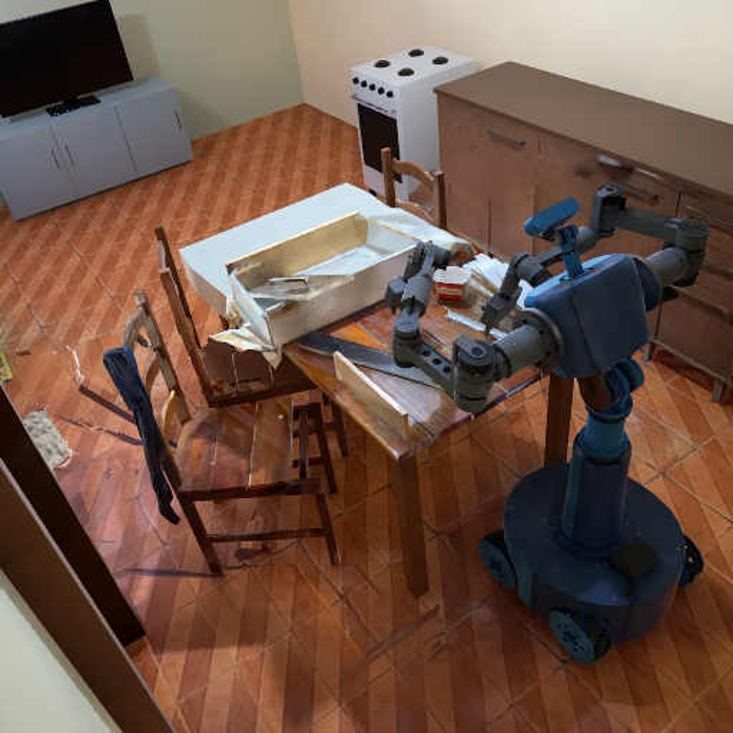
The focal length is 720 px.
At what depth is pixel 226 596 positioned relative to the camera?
2574mm

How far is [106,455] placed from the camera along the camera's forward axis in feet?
10.531

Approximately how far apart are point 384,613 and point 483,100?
2428 millimetres

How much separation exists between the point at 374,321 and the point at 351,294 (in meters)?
0.118

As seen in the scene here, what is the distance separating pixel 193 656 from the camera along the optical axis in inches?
94.81

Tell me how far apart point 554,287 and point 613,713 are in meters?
1.283

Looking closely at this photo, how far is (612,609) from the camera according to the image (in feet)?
6.879

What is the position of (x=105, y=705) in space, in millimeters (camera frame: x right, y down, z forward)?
(-524, 680, 1436)

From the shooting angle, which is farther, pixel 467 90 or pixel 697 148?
pixel 467 90

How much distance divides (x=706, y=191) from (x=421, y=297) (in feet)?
4.537

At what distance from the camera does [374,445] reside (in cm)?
305.7

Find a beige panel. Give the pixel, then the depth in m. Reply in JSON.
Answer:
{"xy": [358, 384], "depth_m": 2.046}

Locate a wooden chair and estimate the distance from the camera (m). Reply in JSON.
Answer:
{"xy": [204, 478], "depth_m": 2.354}

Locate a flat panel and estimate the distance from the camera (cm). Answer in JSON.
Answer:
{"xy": [292, 291], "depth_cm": 219.4}

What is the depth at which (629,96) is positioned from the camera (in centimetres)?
331.7

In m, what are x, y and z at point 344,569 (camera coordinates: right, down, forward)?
(-0.081, 0.737, 2.604)

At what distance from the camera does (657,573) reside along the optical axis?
2148 millimetres

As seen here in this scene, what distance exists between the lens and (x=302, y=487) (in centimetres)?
232.2

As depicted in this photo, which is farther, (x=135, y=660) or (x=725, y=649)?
(x=135, y=660)

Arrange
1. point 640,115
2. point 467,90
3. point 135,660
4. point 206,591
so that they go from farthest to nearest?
point 467,90, point 640,115, point 206,591, point 135,660
